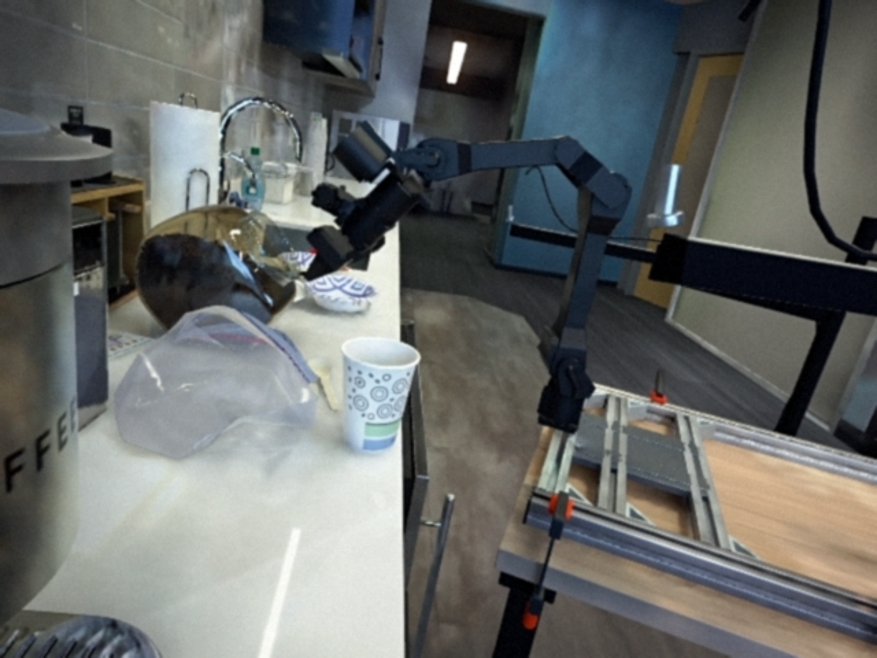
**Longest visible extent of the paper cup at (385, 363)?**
134 millimeters.

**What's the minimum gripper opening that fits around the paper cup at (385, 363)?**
70 millimeters.

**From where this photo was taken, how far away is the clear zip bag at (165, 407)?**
579 millimeters.

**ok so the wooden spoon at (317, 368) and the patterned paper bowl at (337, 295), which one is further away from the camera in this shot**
The patterned paper bowl.

